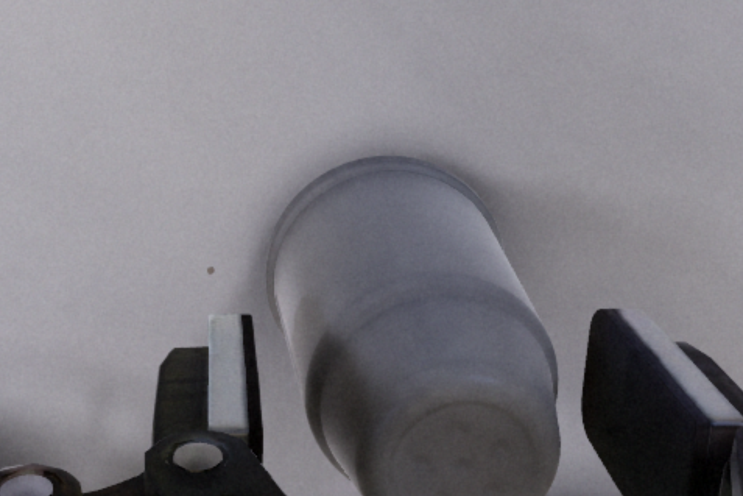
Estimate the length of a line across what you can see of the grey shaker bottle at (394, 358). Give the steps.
True size ≈ 3.7 cm
Endpoints: (299, 391), (535, 311)
Apparent size = √((535 - 299)² + (391 - 311)²) = 249 px
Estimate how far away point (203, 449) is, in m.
0.120
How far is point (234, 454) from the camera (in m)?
0.121
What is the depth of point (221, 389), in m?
0.139
